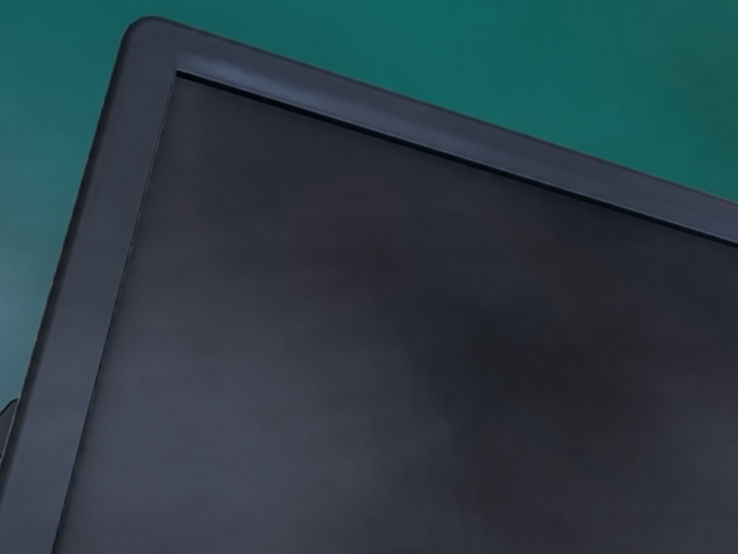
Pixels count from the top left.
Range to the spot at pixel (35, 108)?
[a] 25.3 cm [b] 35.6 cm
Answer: a
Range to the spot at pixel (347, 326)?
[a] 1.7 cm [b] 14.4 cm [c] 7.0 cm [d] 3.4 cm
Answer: b
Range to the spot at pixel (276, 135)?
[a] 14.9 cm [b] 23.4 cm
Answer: a
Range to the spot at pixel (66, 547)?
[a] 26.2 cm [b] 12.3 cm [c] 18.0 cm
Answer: b
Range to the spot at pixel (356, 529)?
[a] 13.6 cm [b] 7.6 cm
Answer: a
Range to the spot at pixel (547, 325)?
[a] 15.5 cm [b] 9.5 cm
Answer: a
